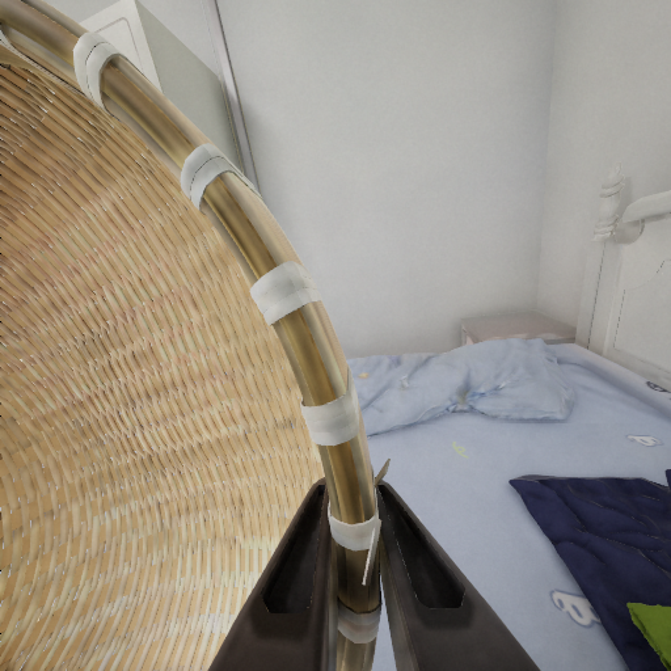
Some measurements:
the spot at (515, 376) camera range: 77.6 cm.
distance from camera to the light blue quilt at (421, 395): 79.9 cm.
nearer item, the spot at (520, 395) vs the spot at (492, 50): The spot at (520, 395).
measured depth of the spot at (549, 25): 107.3 cm.
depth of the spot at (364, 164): 137.4 cm.
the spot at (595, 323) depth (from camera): 89.7 cm.
